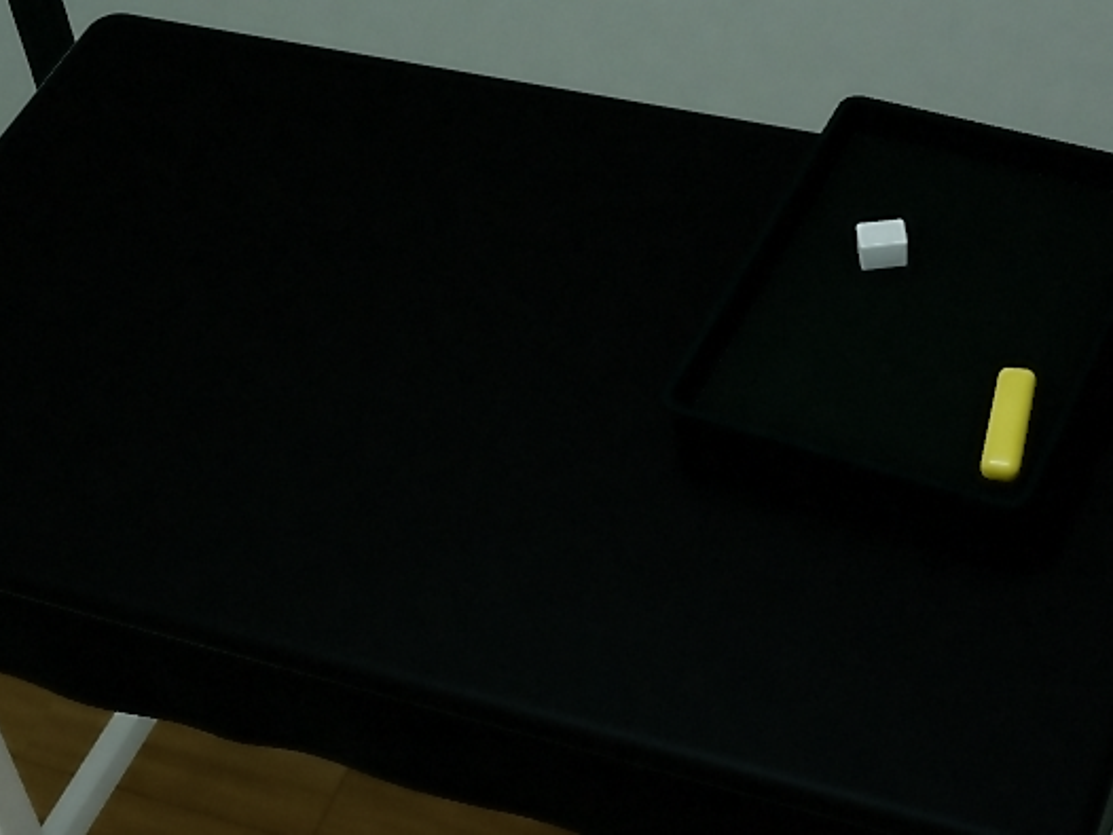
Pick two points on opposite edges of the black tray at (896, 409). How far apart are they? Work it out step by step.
Actual span ≈ 31.5 cm
Edge pixels: (740, 264), (1108, 375)
Apparent span = √((1108 - 740)² + (375 - 264)²) = 384 px
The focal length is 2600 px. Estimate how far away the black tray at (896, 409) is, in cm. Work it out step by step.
Depth = focal length · actual span / apparent span = 2600 · 31.5 / 384 = 213.3 cm
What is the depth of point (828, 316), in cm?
215.9
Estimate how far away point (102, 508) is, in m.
2.180
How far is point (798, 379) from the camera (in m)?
2.110
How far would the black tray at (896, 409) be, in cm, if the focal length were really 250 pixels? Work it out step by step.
Depth = focal length · actual span / apparent span = 250 · 31.5 / 384 = 20.5 cm
